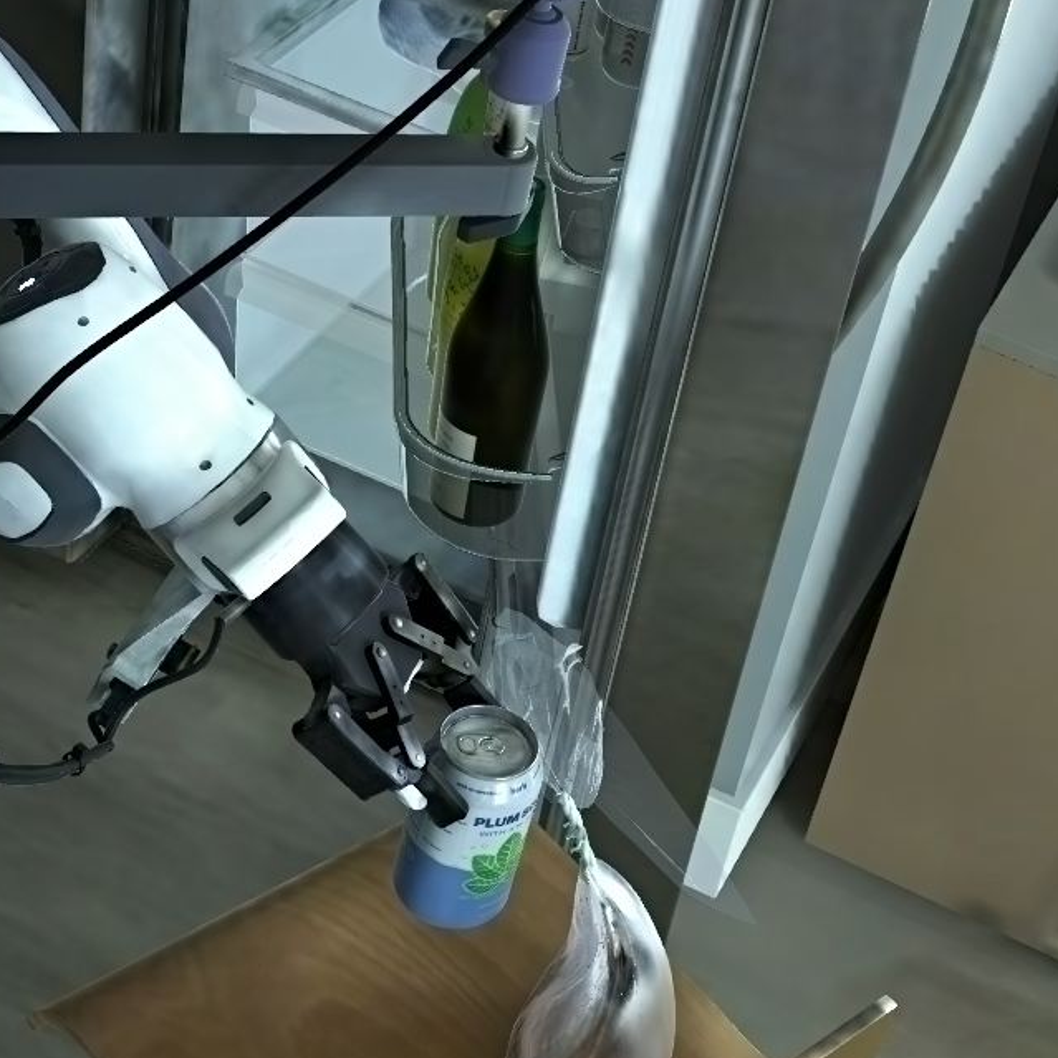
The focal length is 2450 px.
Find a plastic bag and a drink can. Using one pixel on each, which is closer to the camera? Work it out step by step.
Plastic bag: at (588, 1002), depth ≈ 143.1 cm
Drink can: at (505, 775), depth ≈ 128.2 cm
Depths: 128.2 < 143.1
Answer: drink can
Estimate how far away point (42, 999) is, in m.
2.193
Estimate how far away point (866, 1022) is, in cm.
142.1
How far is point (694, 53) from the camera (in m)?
1.503
